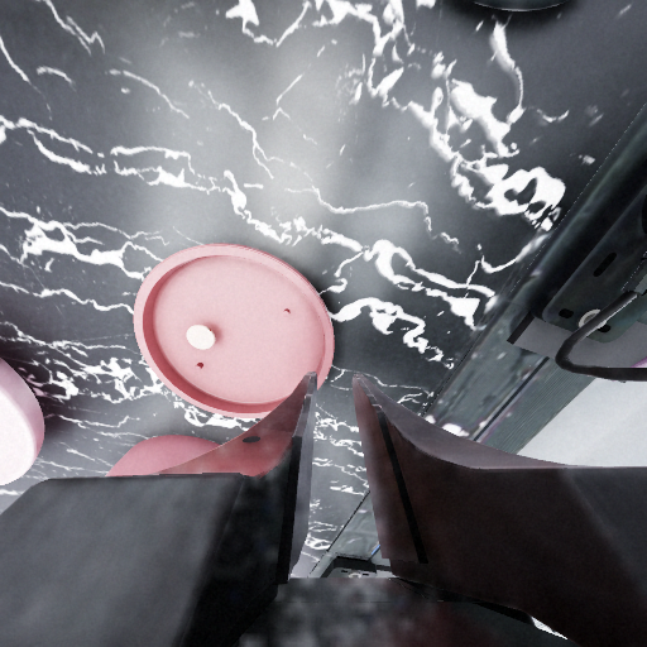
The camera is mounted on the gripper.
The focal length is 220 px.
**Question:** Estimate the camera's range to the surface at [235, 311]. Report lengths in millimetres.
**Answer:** 165 mm

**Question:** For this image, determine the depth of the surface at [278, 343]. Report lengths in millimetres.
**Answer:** 176 mm

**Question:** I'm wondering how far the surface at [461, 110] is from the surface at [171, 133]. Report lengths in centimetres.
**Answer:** 16.2 cm

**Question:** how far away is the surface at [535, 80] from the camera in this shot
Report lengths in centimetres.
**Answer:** 11.5 cm

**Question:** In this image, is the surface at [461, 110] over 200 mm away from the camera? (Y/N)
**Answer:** N

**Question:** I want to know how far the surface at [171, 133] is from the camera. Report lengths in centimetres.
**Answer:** 12.3 cm

